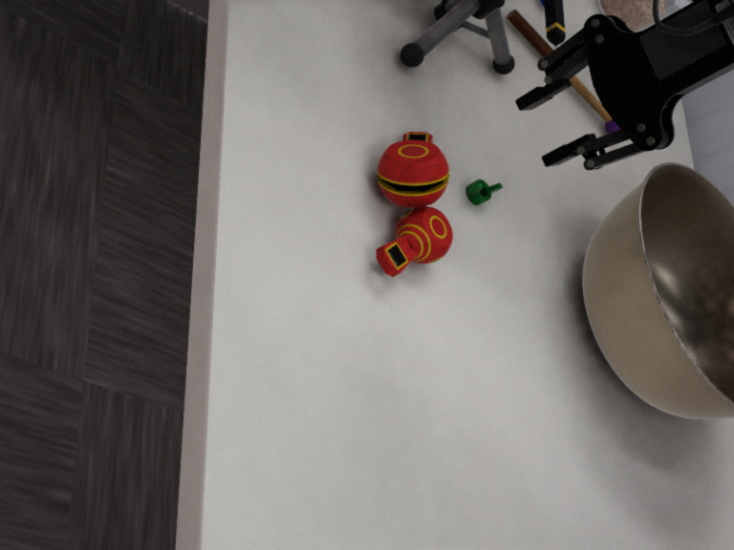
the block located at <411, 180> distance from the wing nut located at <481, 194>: 13.2 cm.
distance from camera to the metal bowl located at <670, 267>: 112.4 cm.
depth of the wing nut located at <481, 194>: 98.5 cm.
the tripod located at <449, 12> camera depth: 99.0 cm.
